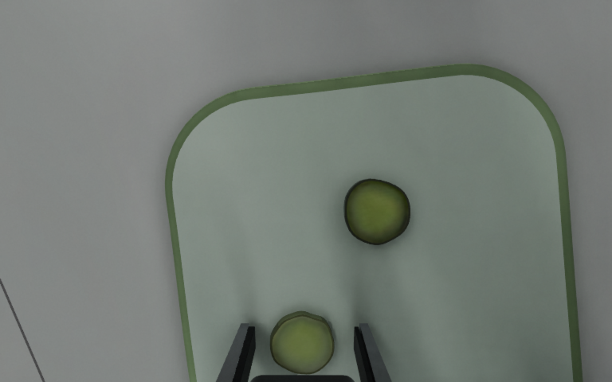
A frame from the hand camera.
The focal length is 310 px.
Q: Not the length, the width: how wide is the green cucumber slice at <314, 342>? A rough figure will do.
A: My estimate is 3 cm.
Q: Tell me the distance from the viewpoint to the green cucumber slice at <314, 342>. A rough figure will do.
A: 15 cm or so.
